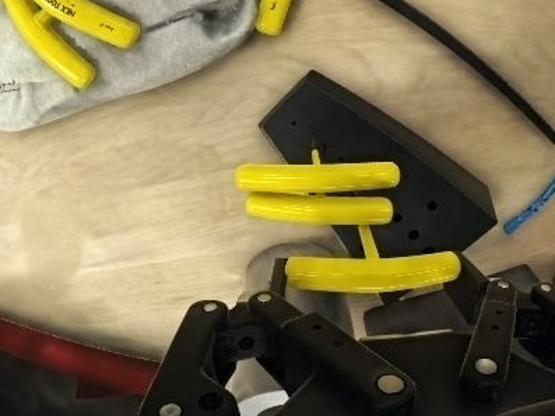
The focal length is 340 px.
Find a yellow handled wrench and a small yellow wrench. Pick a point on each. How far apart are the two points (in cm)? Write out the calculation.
Yellow handled wrench: at (63, 7), depth: about 14.4 cm
Small yellow wrench: at (301, 274), depth: about 13.6 cm
Offset across the image: about 22.3 cm
Depth offset = 14.4 - 13.6 = 0.8 cm
Straight-line distance = sqrt(offset across the image^2 + depth offset^2) = sqrt(22.3^2 + 0.8^2) = 22.3 cm
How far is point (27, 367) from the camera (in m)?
0.30
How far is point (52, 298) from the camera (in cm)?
34.3
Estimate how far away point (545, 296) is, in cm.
10.3
